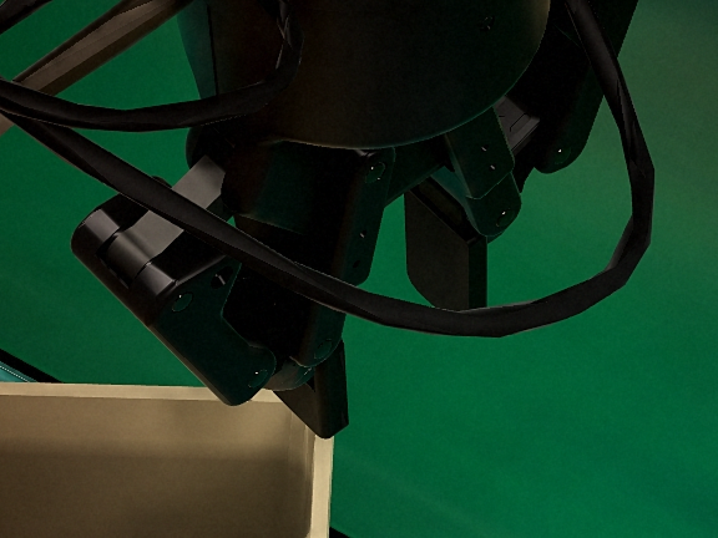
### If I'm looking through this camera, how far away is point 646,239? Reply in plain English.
Its depth is about 69.5 cm.

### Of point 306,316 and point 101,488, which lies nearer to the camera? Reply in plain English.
It looks like point 306,316 is nearer.

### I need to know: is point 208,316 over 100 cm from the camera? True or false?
False

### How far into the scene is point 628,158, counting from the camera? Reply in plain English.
71.0 cm from the camera.

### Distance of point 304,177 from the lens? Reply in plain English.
70.7 cm or so.

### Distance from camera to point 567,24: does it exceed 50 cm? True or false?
True

